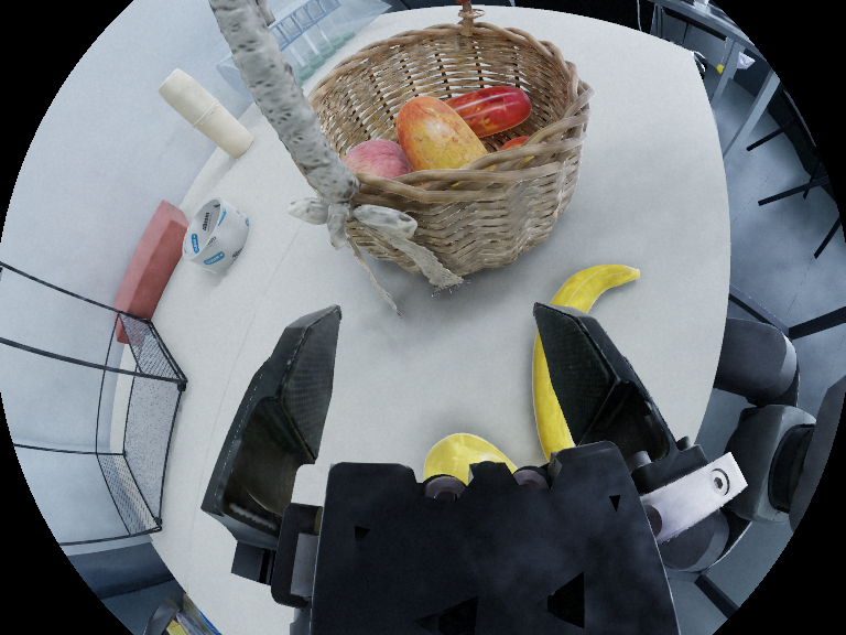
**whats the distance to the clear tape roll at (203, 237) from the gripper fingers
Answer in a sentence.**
The gap between the jaw tips and the clear tape roll at (203, 237) is about 38.0 centimeters.

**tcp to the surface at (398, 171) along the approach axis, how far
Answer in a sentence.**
To be level with the surface at (398, 171), the gripper must still advance 12.1 centimeters.

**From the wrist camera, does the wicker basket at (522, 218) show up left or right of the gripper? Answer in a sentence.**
In this image, the wicker basket at (522, 218) sits on the gripper's right.

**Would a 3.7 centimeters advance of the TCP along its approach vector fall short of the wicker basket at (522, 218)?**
yes

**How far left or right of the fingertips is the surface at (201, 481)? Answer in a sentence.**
The horizontal offset in the image from the tool tip to the surface at (201, 481) is 27.6 centimeters to the left.

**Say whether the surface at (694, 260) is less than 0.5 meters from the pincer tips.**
yes

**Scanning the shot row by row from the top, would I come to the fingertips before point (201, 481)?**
Yes.

